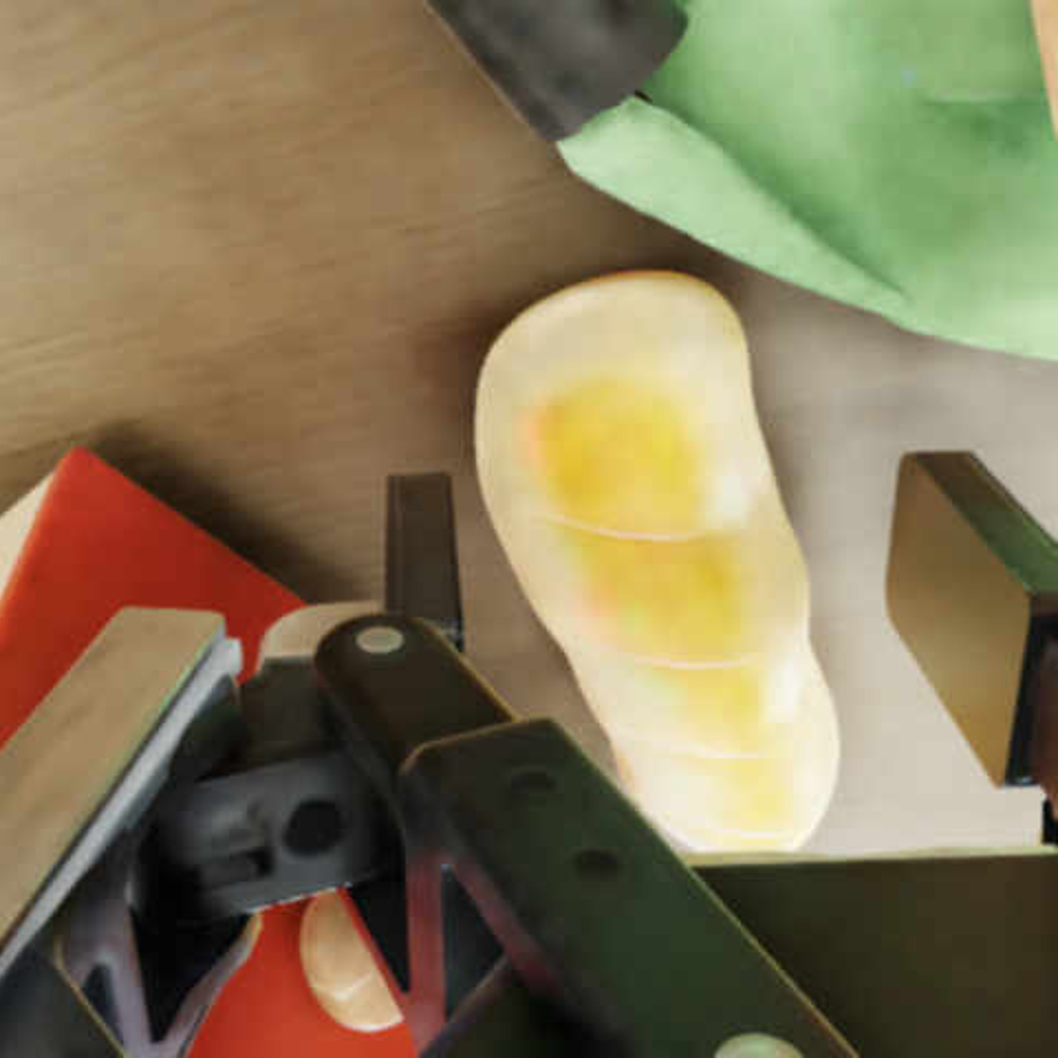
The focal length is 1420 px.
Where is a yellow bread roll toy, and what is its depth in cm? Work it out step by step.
Location: (710, 651)
Edges: (533, 607), (795, 537)
Apparent size = √((795 − 533)² + (607 − 537)²) = 271 px
Actual size ≈ 3.3 cm
Distance = focal length × actual size ÷ apparent size = 1420 × 3.3 ÷ 271 = 17.3 cm
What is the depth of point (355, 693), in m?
0.12
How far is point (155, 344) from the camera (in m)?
0.18
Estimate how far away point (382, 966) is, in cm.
12.1
